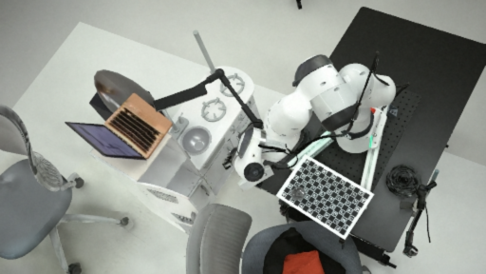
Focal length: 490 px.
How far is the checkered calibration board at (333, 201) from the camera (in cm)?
185.0
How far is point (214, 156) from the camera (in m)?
2.513
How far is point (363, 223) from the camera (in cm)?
183.5
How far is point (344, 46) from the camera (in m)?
2.227
